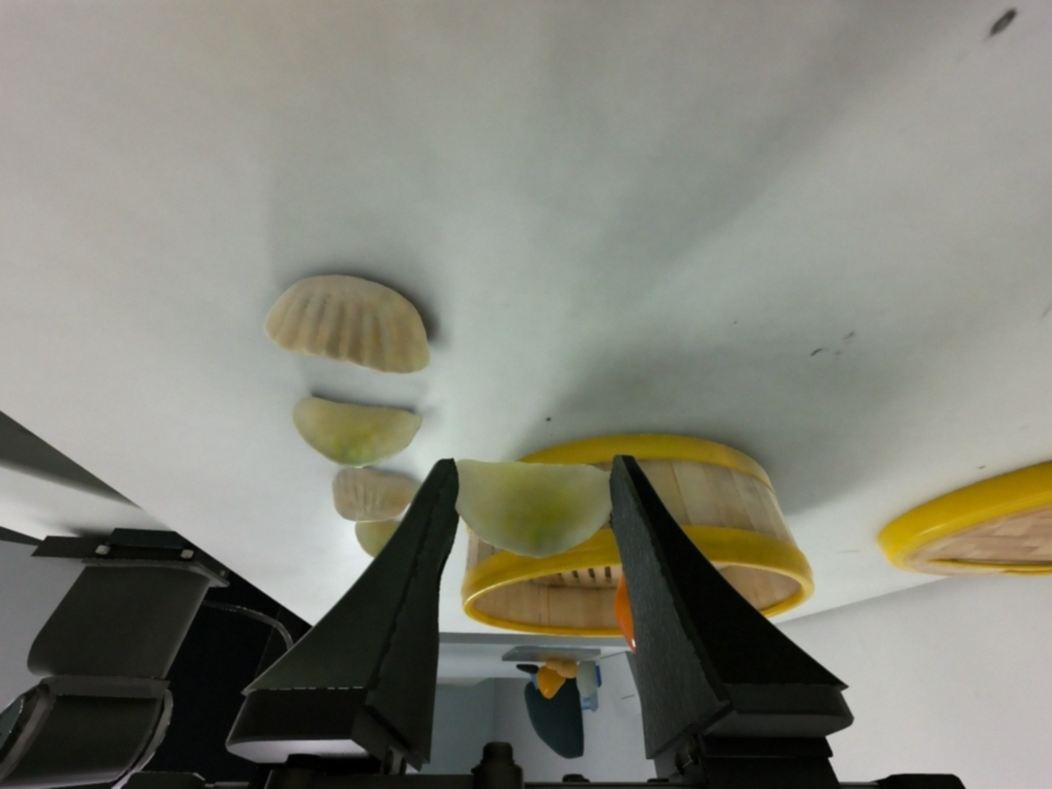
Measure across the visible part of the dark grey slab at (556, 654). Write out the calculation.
Real size ≈ 25.2 cm
Opposite edges: (505, 653), (594, 656)
Size in the image = √((594 - 505)² + (656 - 653)²) = 89 px
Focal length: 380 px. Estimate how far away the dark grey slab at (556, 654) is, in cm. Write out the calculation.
Depth = focal length × real size / size in the image = 380 × 25.2 / 89 = 107.6 cm
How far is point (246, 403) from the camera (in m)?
0.19
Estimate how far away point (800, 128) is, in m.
0.10
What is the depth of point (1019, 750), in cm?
36.7
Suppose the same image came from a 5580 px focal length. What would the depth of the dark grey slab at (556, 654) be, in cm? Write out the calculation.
Depth = focal length × real size / size in the image = 5580 × 25.2 / 89 = 1580.0 cm
